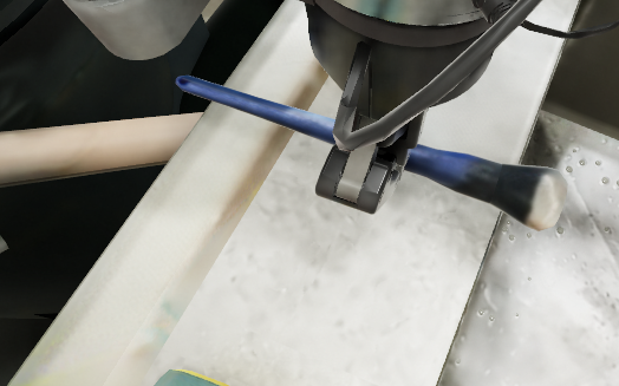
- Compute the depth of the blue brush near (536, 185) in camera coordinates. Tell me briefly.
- 0.292 m.
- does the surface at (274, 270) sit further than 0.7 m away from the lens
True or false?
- False.
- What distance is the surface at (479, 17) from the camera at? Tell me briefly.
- Approximately 0.144 m.
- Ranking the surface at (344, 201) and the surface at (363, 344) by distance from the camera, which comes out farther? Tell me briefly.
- The surface at (363, 344), I'd say.
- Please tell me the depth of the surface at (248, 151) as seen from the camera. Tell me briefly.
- It's roughly 0.371 m from the lens.
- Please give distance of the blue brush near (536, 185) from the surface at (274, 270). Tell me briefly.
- Straight line: 0.162 m.
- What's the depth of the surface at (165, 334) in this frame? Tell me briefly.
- About 0.343 m from the camera.
